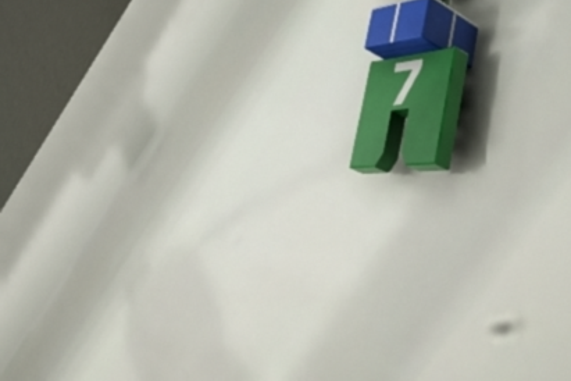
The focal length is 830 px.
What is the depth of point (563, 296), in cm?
18.5
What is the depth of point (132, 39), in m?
0.39
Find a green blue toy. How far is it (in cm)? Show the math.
Position in the image: (413, 88)
Edges: (366, 35), (473, 53)
Apparent span = √((473 − 366)² + (53 − 35)²) = 109 px
Real span ≈ 3.0 cm
Distance = focal length × real span ÷ apparent span = 830 × 3.0 ÷ 109 = 22.8 cm
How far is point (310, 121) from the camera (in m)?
0.27
